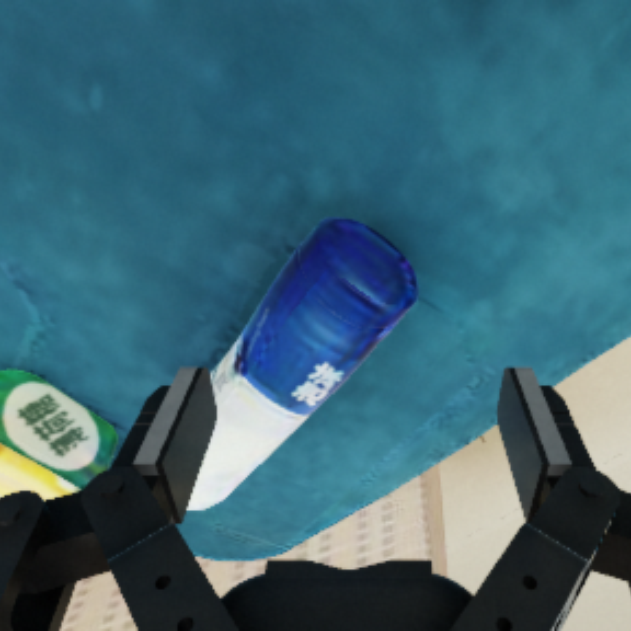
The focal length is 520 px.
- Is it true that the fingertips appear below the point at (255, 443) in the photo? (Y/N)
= N
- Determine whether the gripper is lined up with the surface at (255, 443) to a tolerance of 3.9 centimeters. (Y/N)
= N
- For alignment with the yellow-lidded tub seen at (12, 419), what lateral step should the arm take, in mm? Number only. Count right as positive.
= -169
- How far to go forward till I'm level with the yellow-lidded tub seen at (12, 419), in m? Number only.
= 0.060
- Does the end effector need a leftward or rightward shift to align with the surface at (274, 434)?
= left
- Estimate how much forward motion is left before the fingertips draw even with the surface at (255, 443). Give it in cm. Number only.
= 4.2
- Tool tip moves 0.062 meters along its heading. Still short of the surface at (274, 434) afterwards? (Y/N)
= N
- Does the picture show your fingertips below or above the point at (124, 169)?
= below
